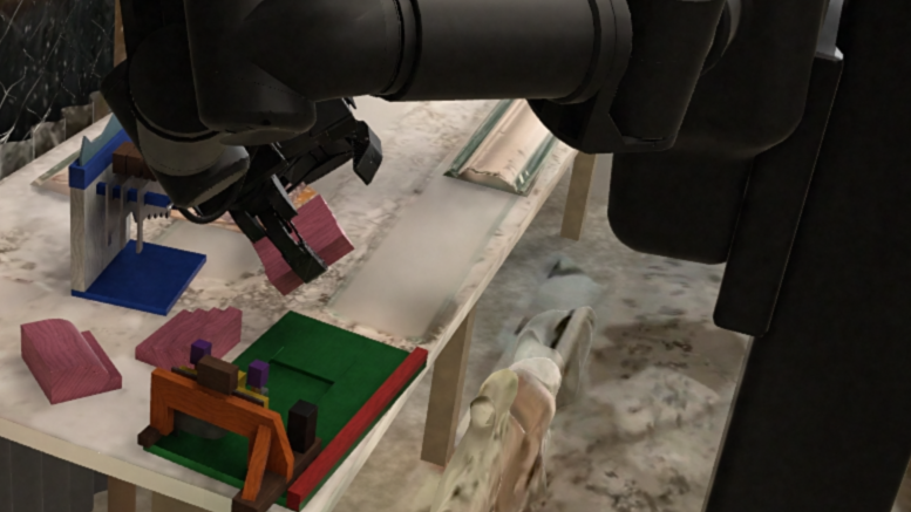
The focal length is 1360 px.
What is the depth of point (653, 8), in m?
0.940
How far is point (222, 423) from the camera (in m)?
1.215
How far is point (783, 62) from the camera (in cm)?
106.9
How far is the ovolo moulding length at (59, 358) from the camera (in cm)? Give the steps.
Real size ≈ 7.5 cm
Endpoints: (28, 366), (103, 349)
Apparent size = √((103 − 28)² + (366 − 349)²) = 77 px
Distance from the camera = focal length × real size / apparent size = 1360 × 7.5 / 77 = 132.5 cm
